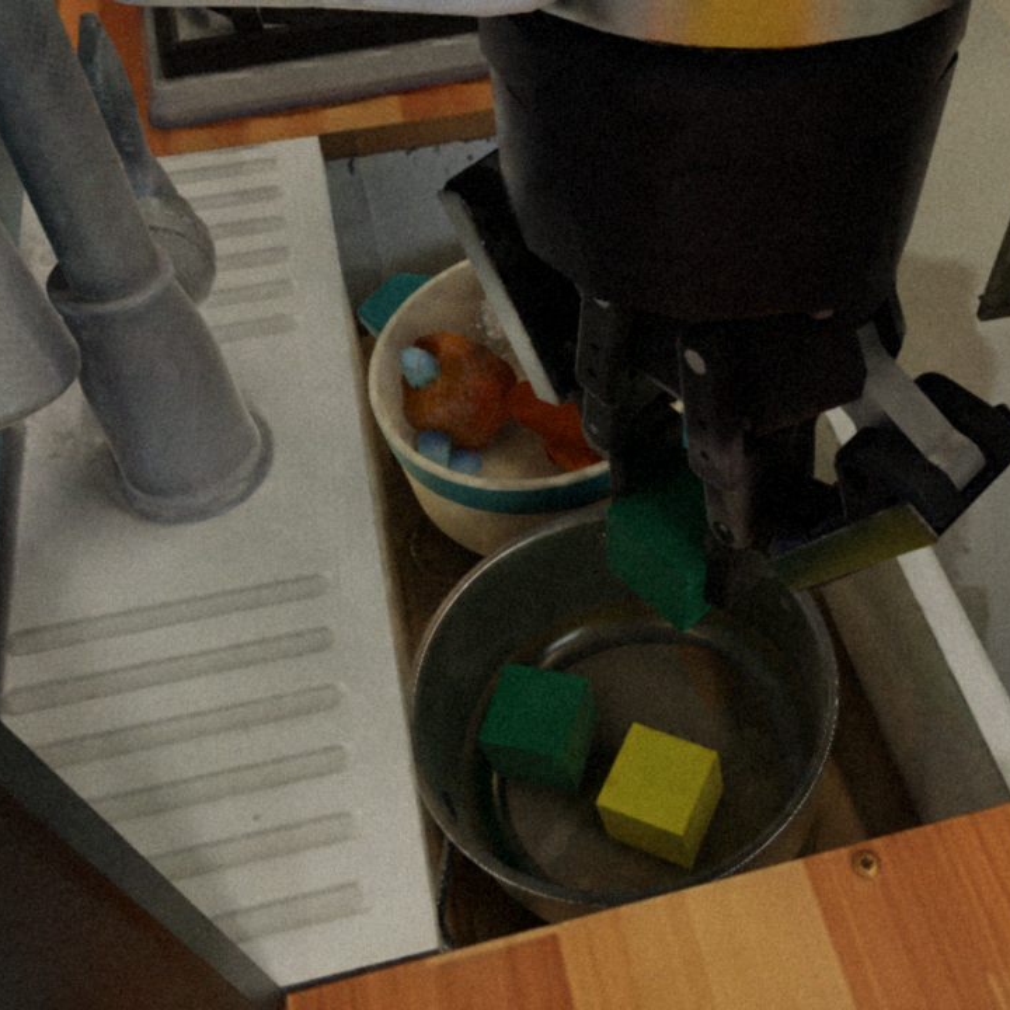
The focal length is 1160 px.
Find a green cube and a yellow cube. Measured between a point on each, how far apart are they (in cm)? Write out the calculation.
Green cube: at (561, 713), depth ≈ 37.4 cm
Yellow cube: at (674, 821), depth ≈ 34.8 cm
Gap across the image ≈ 4.5 cm
Depth gap = 37.4 - 34.8 = 2.6 cm
Straight-line distance = √(gap across the image² + depth gap²) = √(4.5² + 2.6²) = 5.2 cm
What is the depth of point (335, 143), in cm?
46.4
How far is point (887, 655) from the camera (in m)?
0.371
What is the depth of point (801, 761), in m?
0.385
